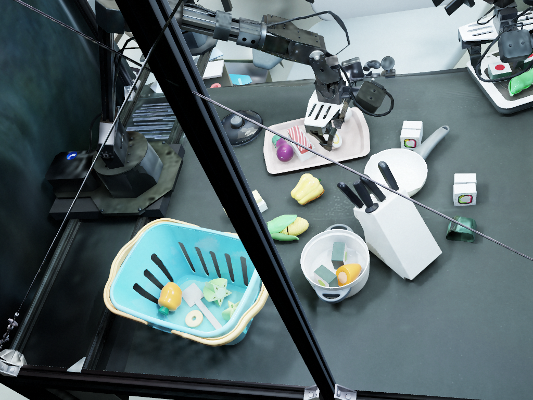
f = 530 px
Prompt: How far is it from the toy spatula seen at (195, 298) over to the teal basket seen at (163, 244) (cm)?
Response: roughly 11.6cm

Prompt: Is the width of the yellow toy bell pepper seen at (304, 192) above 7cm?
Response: no

